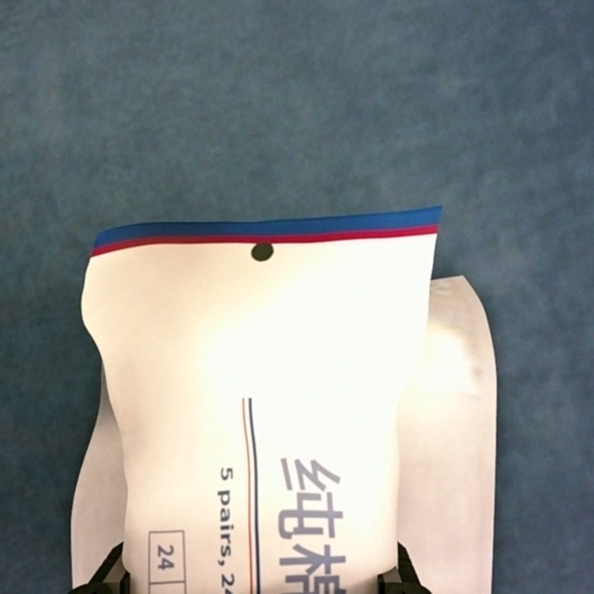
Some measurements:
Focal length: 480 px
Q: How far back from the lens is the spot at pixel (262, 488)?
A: 5.6 in
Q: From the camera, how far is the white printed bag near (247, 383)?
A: 5.8 in
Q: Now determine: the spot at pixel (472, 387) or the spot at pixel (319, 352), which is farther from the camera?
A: the spot at pixel (472, 387)
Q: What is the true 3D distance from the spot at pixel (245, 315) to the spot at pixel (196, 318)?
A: 0.6 in
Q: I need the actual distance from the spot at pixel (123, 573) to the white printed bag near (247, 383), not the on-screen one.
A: 2.7 in
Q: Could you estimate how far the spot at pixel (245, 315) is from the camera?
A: 6.1 in
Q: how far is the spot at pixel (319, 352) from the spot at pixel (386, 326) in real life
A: 0.9 in
